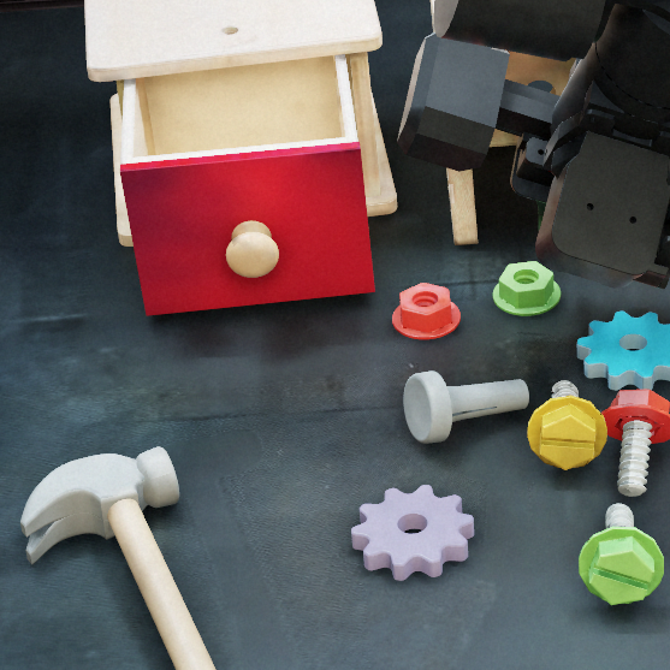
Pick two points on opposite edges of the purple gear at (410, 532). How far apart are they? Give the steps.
Real size ≈ 5.3 cm
Edges: (352, 539), (473, 526)
Size in pixels = √((473 − 352)² + (539 − 526)²) = 122 px
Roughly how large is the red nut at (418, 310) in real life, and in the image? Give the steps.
Real size ≈ 3.3 cm
Edges: (394, 310), (459, 310)
Size in pixels = 459 − 394 = 65 px
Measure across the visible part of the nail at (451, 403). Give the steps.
Real size ≈ 5.9 cm
Edges: (404, 411), (527, 391)
Size in pixels = √((527 − 404)² + (411 − 391)²) = 125 px
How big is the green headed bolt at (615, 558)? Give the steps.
Real size ≈ 3.3 cm
Edges: (596, 533), (646, 596)
Size in pixels = √((646 − 596)² + (596 − 533)²) = 80 px
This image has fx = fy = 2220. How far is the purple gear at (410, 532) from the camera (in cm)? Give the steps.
Depth = focal length × real size / size in pixels = 2220 × 5.3 / 122 = 96.4 cm
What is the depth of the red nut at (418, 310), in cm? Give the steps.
Depth = focal length × real size / size in pixels = 2220 × 3.3 / 65 = 112.7 cm
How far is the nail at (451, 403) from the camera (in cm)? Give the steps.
Depth = focal length × real size / size in pixels = 2220 × 5.9 / 125 = 104.8 cm
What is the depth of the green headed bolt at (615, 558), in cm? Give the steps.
Depth = focal length × real size / size in pixels = 2220 × 3.3 / 80 = 91.6 cm
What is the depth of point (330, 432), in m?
1.043
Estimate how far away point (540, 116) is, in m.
1.015
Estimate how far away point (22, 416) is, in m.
1.063
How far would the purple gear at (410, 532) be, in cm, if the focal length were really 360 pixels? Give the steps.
Depth = focal length × real size / size in pixels = 360 × 5.3 / 122 = 15.6 cm
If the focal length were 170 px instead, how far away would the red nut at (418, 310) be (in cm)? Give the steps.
Depth = focal length × real size / size in pixels = 170 × 3.3 / 65 = 8.6 cm
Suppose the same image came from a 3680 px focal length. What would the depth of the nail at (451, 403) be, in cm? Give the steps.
Depth = focal length × real size / size in pixels = 3680 × 5.9 / 125 = 173.7 cm
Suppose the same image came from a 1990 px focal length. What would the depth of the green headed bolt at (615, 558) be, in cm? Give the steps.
Depth = focal length × real size / size in pixels = 1990 × 3.3 / 80 = 82.1 cm
